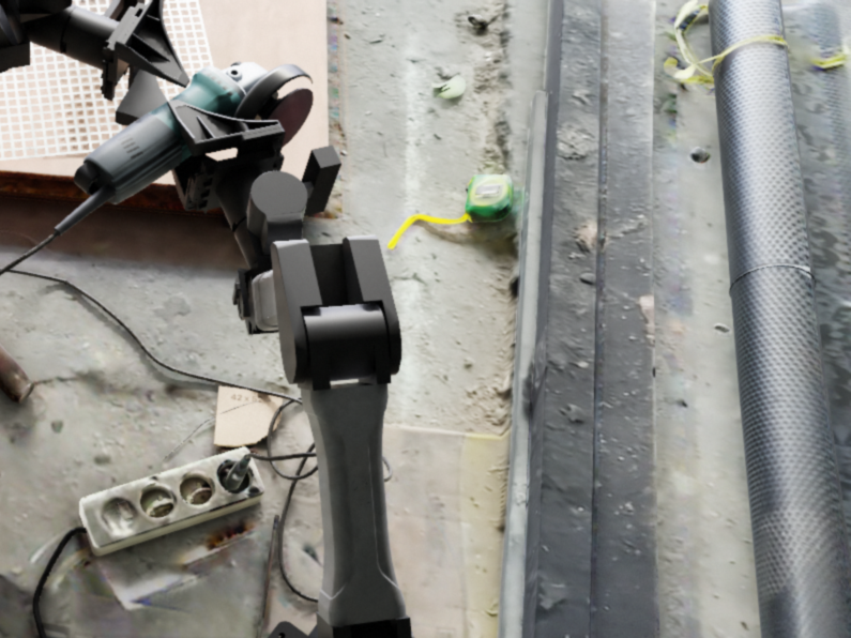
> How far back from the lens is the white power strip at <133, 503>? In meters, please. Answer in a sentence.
Looking through the camera, the white power strip at <133, 503> is about 1.39 meters away.
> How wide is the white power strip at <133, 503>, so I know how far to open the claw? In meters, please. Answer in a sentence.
The width of the white power strip at <133, 503> is 0.07 meters.
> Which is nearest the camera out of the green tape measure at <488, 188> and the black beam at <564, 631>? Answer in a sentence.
The nearer to the camera, of the green tape measure at <488, 188> and the black beam at <564, 631>, is the black beam.
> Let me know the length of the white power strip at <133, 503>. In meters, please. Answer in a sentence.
The longest visible dimension of the white power strip at <133, 503> is 0.20 meters.
